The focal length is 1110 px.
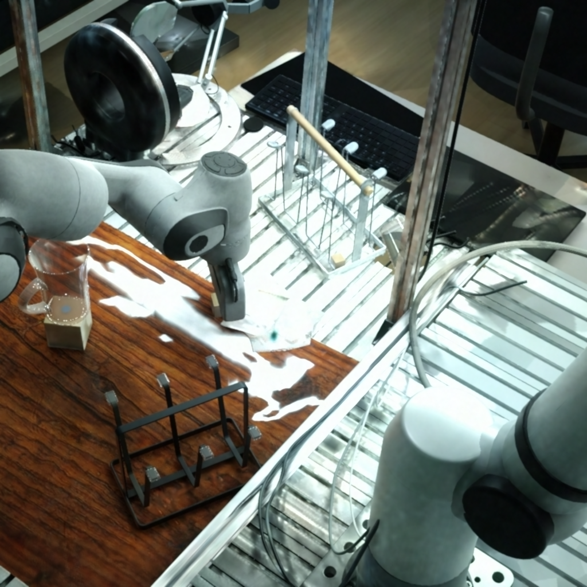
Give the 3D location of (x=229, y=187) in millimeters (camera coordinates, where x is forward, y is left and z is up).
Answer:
(1629, 94, 156)

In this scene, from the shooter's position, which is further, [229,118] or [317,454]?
[229,118]

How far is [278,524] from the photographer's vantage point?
4.987 feet

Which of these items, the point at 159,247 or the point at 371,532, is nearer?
the point at 371,532

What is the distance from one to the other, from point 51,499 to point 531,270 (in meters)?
0.868

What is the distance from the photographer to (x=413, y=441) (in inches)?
45.30

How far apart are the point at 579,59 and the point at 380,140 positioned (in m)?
0.691

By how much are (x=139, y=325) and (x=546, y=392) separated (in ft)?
3.054

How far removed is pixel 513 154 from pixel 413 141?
0.670 feet

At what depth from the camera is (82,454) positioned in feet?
5.471

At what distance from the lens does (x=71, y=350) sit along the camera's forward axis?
71.01 inches

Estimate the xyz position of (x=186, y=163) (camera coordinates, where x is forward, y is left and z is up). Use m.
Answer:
(2.129, 0.204, 0.249)

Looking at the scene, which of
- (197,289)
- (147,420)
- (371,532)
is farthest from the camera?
(197,289)

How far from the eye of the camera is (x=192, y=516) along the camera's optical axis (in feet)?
5.251

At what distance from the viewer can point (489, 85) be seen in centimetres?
284.3

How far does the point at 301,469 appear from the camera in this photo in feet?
5.239

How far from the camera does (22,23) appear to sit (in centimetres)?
187.6
